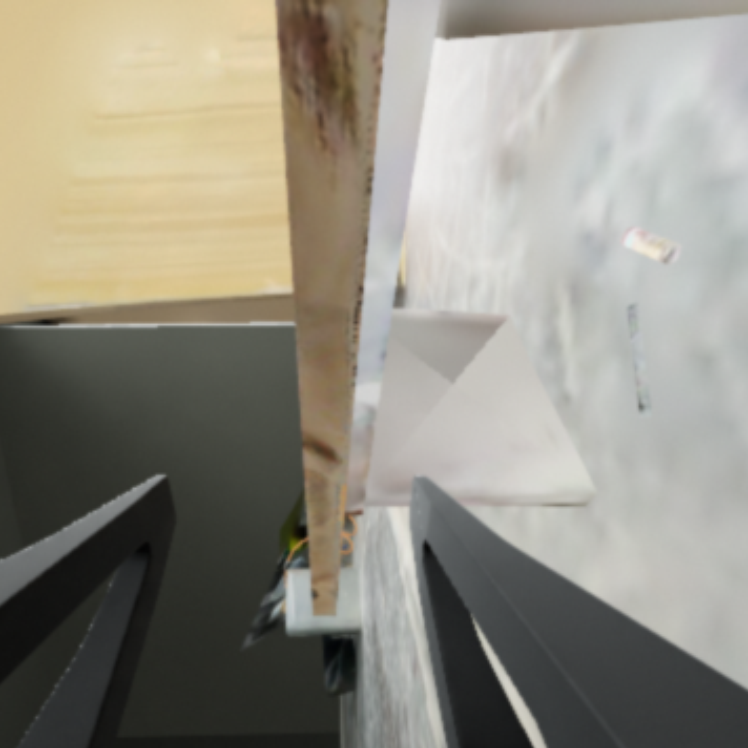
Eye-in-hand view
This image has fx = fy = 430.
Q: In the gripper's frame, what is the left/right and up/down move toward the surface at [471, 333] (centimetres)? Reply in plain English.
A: The in-plane displacement from the gripper axis to the surface at [471, 333] amounts to 15.9cm right and 8.8cm down.
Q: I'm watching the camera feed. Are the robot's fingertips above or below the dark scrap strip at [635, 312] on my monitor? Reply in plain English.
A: The robot's fingertips appear below the dark scrap strip at [635, 312] in the 2D image.
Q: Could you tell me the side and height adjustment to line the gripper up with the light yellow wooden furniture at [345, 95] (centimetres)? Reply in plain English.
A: Lining up the fingers on the light yellow wooden furniture at [345, 95] means moving them 1.2cm right and 8.3cm up.
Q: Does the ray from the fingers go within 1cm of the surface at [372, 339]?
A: No
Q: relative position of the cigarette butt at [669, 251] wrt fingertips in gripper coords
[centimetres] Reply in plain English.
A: My fingers reach the cigarette butt at [669, 251] once I move 20.8cm right, 2.6cm up and 17.7cm forward.
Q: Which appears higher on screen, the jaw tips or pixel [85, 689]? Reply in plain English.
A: In the picture, the jaw tips appear higher than pixel [85, 689].
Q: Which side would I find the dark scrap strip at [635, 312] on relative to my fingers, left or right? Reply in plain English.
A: To bring the tool in line with the dark scrap strip at [635, 312], nudge it right.
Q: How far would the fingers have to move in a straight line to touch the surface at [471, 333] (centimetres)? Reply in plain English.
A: The separation between the fingertips and the surface at [471, 333] measures 38.8cm.
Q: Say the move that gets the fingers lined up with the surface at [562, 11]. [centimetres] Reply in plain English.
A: For the TCP to aim directly at the surface at [562, 11], the required in-plane correction is 7.0cm right and 10.7cm up.
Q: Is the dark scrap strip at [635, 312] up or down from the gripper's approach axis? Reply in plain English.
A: For pointing at the dark scrap strip at [635, 312], the required vertical shift in the gripper's own frame is down.
